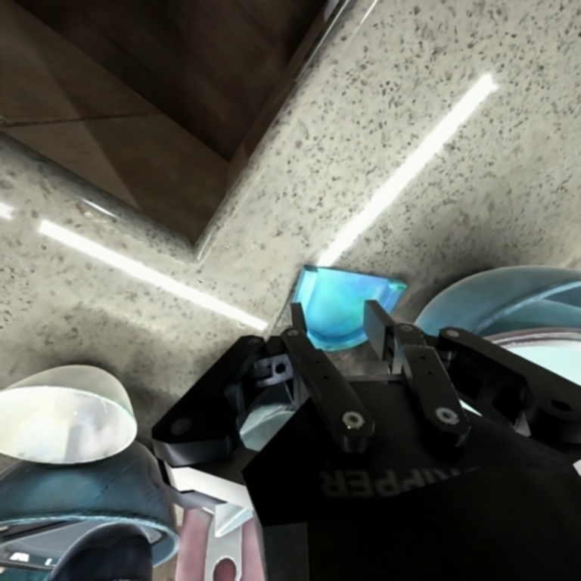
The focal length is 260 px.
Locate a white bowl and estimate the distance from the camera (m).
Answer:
[82,411], 0.303 m

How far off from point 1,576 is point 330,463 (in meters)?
0.563

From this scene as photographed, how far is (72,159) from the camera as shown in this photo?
275 millimetres

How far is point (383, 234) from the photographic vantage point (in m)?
0.255

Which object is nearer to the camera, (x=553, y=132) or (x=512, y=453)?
(x=512, y=453)

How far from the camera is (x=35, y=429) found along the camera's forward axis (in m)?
0.276

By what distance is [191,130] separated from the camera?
882 mm

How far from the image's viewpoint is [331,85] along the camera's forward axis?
0.182 m

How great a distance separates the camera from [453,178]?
0.234 meters

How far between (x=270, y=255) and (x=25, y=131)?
0.270 metres

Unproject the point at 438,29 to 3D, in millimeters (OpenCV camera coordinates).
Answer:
(98, -172, 174)

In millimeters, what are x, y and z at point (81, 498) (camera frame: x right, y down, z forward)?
(-207, 207, 262)

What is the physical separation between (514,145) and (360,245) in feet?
0.494

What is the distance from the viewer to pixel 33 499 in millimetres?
251

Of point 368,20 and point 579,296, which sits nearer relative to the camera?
point 368,20

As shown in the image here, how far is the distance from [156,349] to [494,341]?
1.016 feet

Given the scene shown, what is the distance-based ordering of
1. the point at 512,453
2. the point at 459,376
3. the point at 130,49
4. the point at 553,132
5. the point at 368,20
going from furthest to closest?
the point at 130,49
the point at 553,132
the point at 368,20
the point at 459,376
the point at 512,453

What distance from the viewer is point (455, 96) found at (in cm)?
19.8
